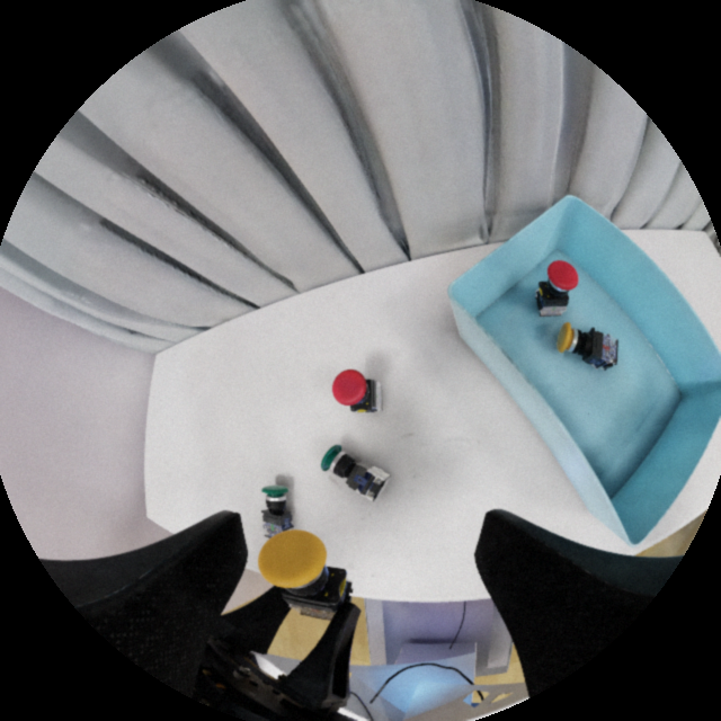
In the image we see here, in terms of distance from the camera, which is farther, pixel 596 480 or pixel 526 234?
pixel 526 234

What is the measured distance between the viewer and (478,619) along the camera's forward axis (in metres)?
0.483

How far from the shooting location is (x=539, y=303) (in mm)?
271

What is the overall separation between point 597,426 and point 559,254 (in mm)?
246

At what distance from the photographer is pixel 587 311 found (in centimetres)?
24.8

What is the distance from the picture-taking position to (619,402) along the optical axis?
0.202 metres

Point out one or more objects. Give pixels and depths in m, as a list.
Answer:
- red button [350, 383]: 0.264 m
- yellow button [605, 346]: 0.206 m
- green button [376, 481]: 0.265 m

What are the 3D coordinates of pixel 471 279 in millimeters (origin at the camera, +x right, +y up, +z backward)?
(111, 81, -237)

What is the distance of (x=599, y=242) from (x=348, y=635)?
45.5 centimetres

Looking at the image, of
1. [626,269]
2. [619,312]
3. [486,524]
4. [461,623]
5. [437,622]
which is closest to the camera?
[486,524]

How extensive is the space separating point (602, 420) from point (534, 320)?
6.08 inches

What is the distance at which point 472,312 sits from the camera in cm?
29.5

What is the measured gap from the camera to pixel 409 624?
553 millimetres

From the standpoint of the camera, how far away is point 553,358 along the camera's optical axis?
255 millimetres

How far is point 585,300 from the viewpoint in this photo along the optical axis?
25.2cm

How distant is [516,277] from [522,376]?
0.578 feet

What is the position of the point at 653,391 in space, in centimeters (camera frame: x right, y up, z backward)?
(38.0, -4.0, -17.9)
